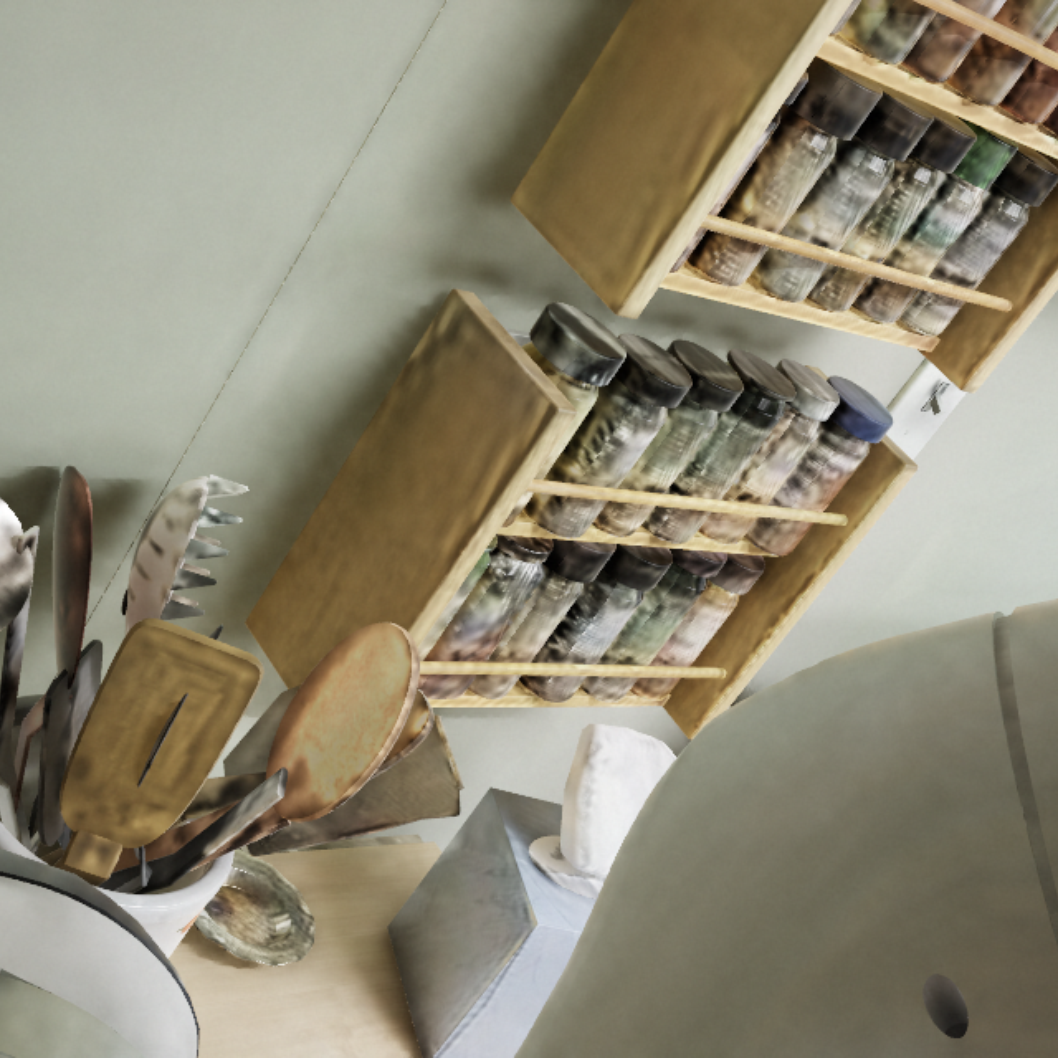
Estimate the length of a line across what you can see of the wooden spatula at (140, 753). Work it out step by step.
Physical size ≈ 6.0 cm
Endpoints: (83, 725), (203, 785)
Size in the image = sqrt((203 - 83)^2 + (785 - 725)^2) = 134 px
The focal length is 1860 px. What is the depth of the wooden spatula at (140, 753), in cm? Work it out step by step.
Depth = focal length * physical size / size in the image = 1860 * 6.0 / 134 = 83.3 cm
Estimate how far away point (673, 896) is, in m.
0.330
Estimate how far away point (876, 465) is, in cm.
110.7
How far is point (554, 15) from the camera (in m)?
0.842
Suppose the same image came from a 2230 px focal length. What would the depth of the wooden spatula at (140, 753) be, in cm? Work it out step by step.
Depth = focal length * physical size / size in the image = 2230 * 6.0 / 134 = 99.9 cm
